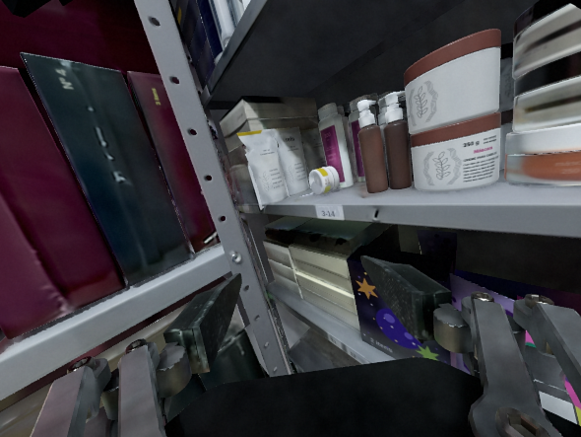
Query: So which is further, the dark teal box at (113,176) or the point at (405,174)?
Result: The point at (405,174) is the more distant one.
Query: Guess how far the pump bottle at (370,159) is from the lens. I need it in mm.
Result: 307 millimeters from the camera.
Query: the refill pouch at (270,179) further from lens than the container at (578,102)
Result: Yep
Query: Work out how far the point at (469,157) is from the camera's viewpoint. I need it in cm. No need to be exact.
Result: Its depth is about 21 centimeters.
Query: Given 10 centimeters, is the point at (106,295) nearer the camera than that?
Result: Nope
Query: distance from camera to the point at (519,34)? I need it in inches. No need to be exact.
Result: It's roughly 7 inches from the lens.
